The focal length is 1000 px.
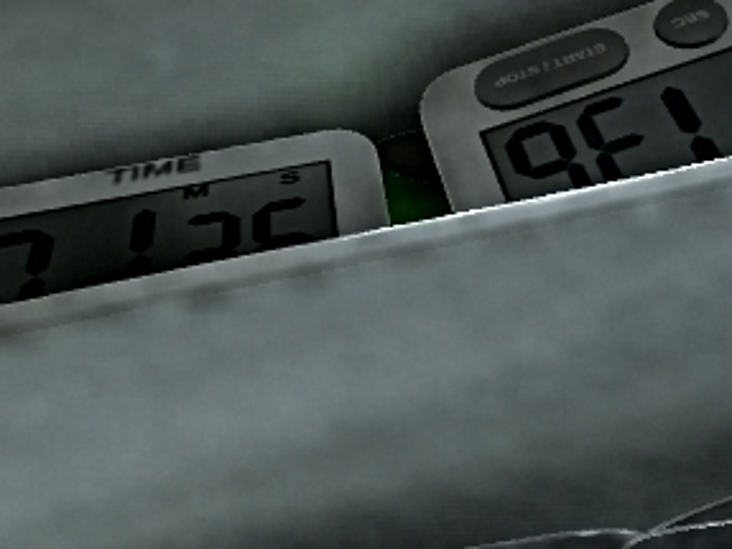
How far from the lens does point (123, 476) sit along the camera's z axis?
0.12 m

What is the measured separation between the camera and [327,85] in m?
0.20

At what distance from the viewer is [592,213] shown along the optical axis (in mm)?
113

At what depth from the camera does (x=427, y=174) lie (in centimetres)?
18.7

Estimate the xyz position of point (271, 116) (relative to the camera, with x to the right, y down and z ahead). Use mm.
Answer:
(-18, -30, 199)

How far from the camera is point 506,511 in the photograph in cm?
13.4

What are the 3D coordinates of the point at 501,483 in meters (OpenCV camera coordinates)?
(0.019, 0.029, 0.134)

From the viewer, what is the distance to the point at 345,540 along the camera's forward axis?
0.13 metres

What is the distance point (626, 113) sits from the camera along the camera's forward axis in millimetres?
164

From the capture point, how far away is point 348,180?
17.0cm

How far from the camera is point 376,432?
12.6 cm
